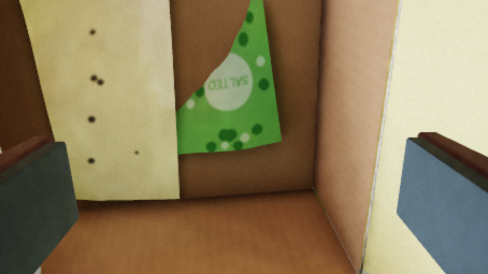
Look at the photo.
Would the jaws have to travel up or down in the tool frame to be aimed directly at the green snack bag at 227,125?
down
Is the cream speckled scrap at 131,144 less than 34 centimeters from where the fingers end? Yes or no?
yes
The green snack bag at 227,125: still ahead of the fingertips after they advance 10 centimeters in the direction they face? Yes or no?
yes
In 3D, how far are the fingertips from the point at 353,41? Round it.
16 centimeters
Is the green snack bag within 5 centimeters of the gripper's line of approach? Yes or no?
yes
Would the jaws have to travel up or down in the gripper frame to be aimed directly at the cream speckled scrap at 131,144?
down
